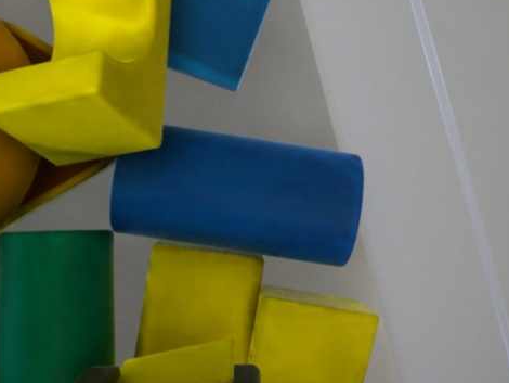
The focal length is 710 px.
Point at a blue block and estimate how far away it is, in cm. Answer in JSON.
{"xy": [261, 190], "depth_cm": 17.1}
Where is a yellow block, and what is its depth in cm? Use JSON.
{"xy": [114, 113], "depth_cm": 15.1}
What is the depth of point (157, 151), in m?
0.17
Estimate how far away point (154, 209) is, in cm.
17.1
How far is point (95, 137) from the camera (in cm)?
16.1
